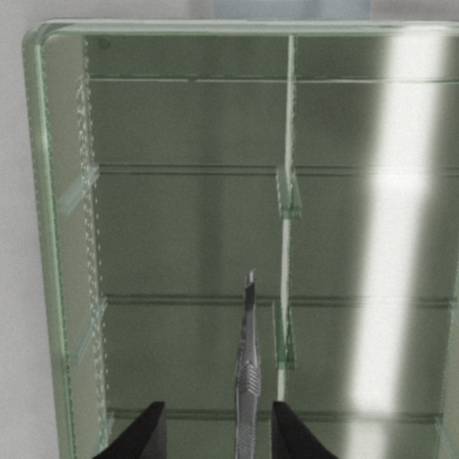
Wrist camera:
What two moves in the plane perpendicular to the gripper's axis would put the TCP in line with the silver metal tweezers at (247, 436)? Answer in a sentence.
Aligning the claw with the silver metal tweezers at (247, 436) in the tool frame takes 0.8 cm to the right and 2.4 cm down.
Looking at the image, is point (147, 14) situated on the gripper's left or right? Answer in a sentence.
To bring the tool in line with point (147, 14), nudge it left.
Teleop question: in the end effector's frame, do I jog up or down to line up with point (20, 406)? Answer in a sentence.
In the tool frame, the vertical direction toward point (20, 406) is down.
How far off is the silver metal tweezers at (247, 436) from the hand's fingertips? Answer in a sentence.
From the fingertips, the distance to the silver metal tweezers at (247, 436) comes to 3.4 cm.
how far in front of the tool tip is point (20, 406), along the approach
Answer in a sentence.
To be level with point (20, 406), the gripper must still advance 7.9 cm.
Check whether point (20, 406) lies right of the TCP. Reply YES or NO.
NO
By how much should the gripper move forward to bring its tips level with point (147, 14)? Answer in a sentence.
The fingertips would come level with point (147, 14) after a forward move of 7.9 cm.
